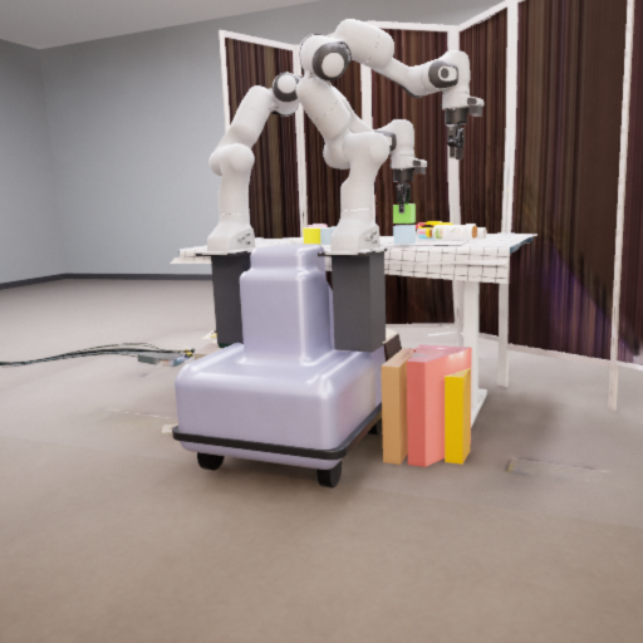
The yellow box at (461, 379) lies at roughly 2.08 m from the camera.
Out of point (415, 42) and the white bottle at (459, 230), closest to the camera is the white bottle at (459, 230).
Measured point to point, the red box at (421, 442) and the white checkered tablecloth at (402, 259) are 0.66 m apart.
Between the red box at (421, 442) and point (631, 310), the more distant from the lens is point (631, 310).
Along the camera's viewing axis, the white checkered tablecloth at (402, 259) is 2.27 m out.
Between point (487, 246) and point (545, 8), the one that comes first in depth is point (487, 246).
Comparing point (319, 104) with point (587, 18), the nearer to the camera is point (319, 104).
From where the picture was taken, point (448, 391) is about 2.11 m away.
